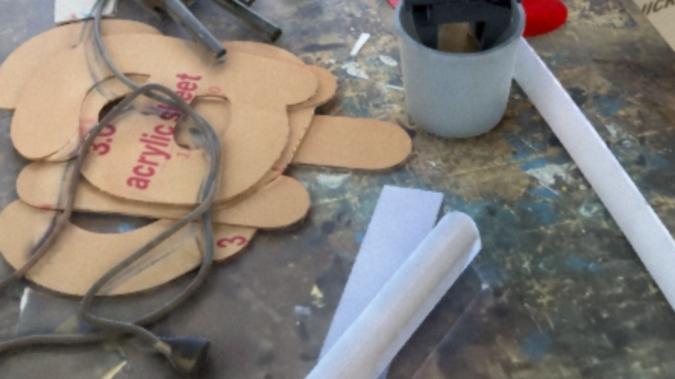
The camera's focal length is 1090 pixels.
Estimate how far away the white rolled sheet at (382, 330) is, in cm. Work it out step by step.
True size ≈ 3.8 cm
Opposite edges: (362, 313), (401, 346)
Size in the image = √((401 - 362)² + (346 - 313)²) = 51 px
Depth = focal length · true size / size in the image = 1090 · 3.8 / 51 = 81.2 cm
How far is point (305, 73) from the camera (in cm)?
107.9
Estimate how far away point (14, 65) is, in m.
1.13
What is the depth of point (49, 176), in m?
1.00
